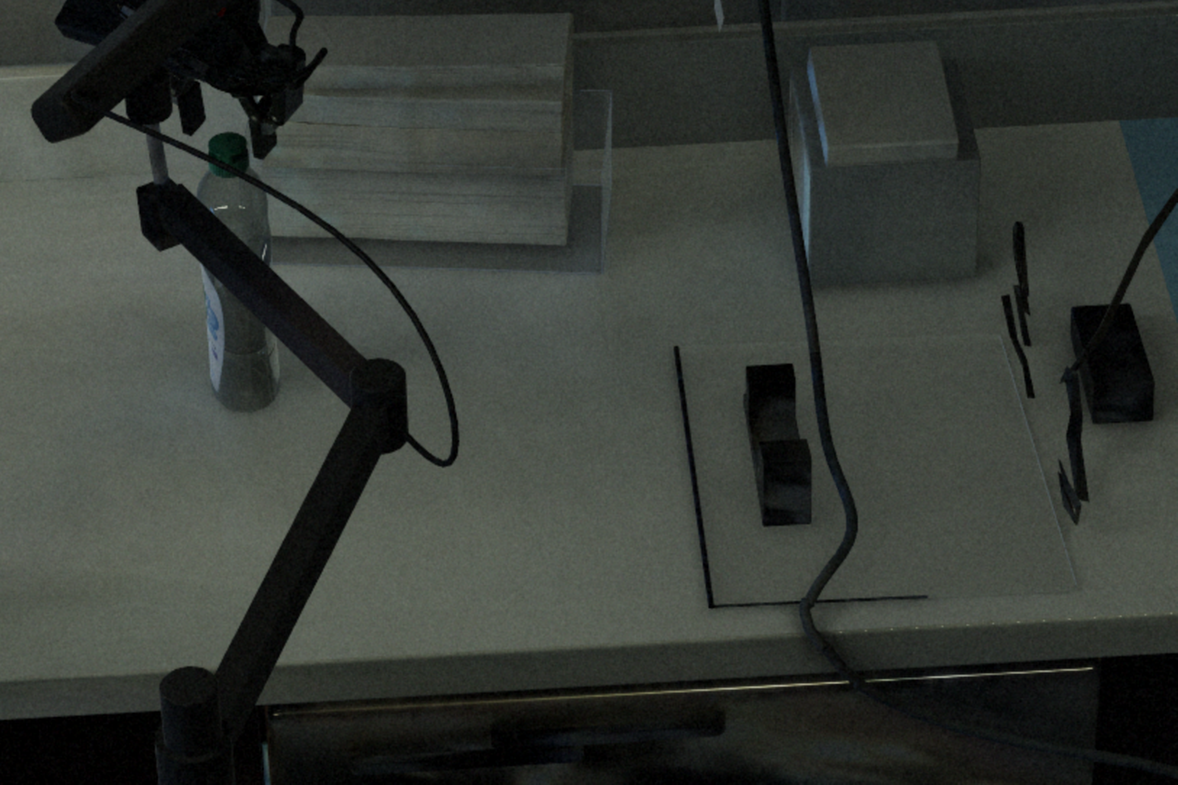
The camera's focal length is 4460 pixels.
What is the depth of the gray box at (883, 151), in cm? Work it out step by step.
True size ≈ 18.4 cm
Edges: (878, 43), (891, 280)
Size in pixels = sqrt((891 - 878)^2 + (280 - 43)^2) = 237 px
Distance from the camera = focal length * true size / size in pixels = 4460 * 18.4 / 237 = 346.3 cm
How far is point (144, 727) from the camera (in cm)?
319.6
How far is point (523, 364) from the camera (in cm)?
338.6
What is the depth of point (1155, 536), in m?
3.207
